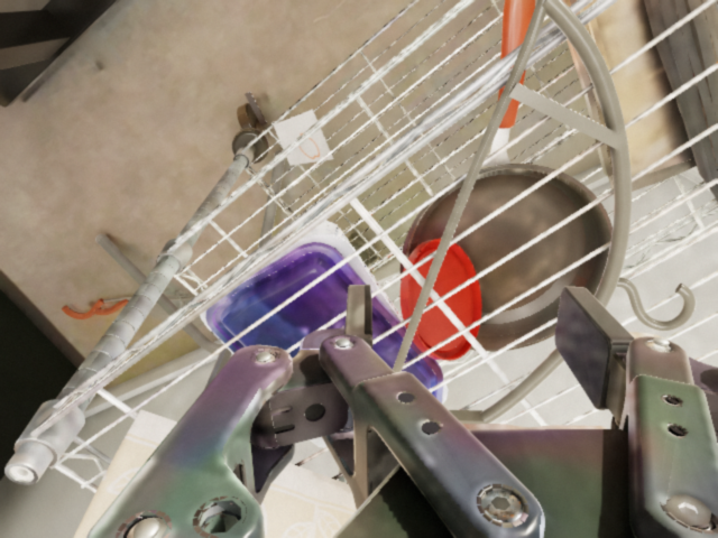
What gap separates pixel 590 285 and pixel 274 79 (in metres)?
0.88

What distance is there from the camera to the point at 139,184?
1.32 meters

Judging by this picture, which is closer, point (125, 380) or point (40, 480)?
point (40, 480)

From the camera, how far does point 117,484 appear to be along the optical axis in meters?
0.33

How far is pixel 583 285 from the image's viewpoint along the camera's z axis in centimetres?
64.1

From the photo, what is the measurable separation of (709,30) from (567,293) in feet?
1.47

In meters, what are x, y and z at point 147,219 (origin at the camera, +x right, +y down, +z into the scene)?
(-0.576, -0.136, 1.366)

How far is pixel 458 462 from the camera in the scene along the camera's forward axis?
0.249 ft

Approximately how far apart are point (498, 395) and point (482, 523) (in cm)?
85.7

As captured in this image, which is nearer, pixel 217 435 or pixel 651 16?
pixel 217 435

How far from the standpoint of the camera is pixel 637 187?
1.941 feet

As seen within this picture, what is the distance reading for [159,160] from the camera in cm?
128.7

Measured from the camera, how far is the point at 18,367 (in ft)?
4.63

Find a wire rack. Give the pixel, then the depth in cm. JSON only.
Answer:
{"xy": [61, 413], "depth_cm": 37.1}

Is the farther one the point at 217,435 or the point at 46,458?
the point at 46,458

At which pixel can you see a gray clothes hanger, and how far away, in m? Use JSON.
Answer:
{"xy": [582, 47], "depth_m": 0.236}

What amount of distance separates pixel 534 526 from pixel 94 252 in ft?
5.10

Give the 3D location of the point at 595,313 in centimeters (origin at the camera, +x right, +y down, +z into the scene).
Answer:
(6.6, 1.2, 14.1)

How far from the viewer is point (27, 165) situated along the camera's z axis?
1.29m
